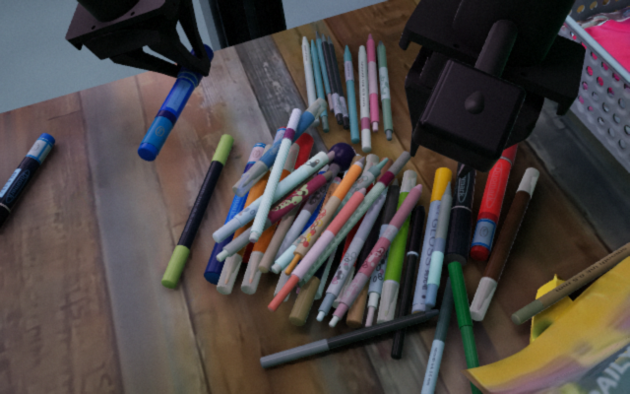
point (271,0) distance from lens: 91.6 cm
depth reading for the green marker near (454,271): 51.0 cm
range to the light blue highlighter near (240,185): 55.9 cm
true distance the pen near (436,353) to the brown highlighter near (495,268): 8.5 cm
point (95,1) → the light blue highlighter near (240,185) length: 18.0 cm
